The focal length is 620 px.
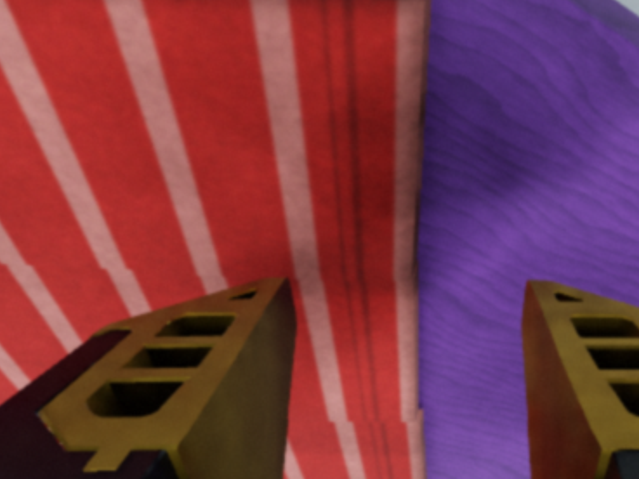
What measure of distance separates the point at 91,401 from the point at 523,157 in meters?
0.097

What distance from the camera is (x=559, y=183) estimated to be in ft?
0.452

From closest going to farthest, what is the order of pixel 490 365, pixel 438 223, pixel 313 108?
pixel 313 108
pixel 438 223
pixel 490 365

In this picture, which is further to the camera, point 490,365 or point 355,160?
point 490,365

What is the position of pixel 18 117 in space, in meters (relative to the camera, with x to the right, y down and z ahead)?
(-0.061, -0.025, 0.142)

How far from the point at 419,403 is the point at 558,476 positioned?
0.134 metres

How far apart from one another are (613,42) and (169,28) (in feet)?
0.274

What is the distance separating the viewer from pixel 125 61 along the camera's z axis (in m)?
0.127

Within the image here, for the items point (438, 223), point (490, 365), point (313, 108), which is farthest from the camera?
point (490, 365)

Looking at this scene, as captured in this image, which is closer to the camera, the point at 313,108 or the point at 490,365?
the point at 313,108

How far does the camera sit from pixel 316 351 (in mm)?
193

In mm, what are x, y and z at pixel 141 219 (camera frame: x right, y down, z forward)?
(-41, -5, 159)

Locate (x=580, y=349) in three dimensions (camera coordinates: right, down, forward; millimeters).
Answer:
(39, 16, 87)

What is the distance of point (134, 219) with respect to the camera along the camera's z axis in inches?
6.29

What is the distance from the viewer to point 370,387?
0.672 ft

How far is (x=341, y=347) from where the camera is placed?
190mm

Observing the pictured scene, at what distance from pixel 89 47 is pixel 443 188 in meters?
0.078

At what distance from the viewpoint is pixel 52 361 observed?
214 mm

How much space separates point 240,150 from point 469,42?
54mm

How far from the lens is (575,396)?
0.246ft

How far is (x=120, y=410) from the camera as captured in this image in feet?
0.306
